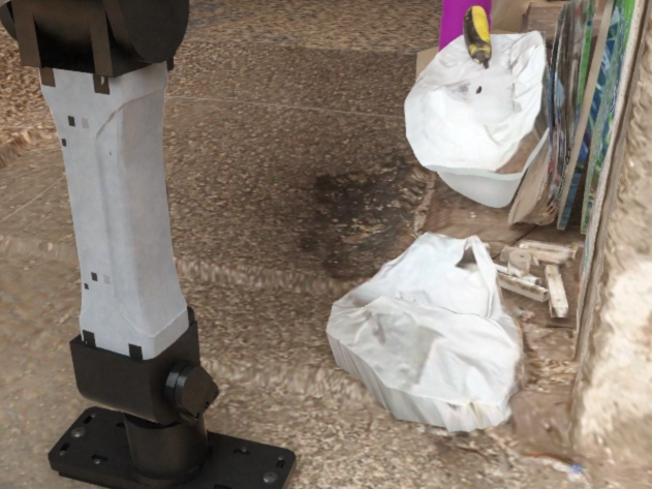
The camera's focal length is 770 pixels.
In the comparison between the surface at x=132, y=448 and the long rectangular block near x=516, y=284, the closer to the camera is the surface at x=132, y=448.
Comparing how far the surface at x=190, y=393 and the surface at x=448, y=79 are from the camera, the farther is the surface at x=448, y=79.
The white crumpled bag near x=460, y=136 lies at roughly 95.5 cm from the camera.
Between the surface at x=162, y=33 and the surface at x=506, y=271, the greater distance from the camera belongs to the surface at x=506, y=271.
